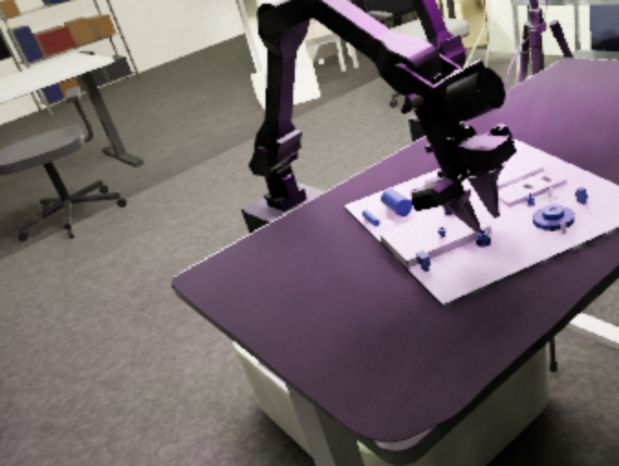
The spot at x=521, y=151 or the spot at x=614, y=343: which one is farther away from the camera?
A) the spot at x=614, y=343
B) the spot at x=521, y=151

A) the spot at x=614, y=343

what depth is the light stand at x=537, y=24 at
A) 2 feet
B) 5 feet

B) 5 feet

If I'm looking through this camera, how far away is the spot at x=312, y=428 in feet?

3 feet

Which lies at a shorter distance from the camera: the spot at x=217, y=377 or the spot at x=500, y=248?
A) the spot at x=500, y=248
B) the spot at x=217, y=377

A) the spot at x=500, y=248

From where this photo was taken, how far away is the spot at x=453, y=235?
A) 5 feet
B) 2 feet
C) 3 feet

C) 3 feet

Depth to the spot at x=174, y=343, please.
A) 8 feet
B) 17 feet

A) 8 feet

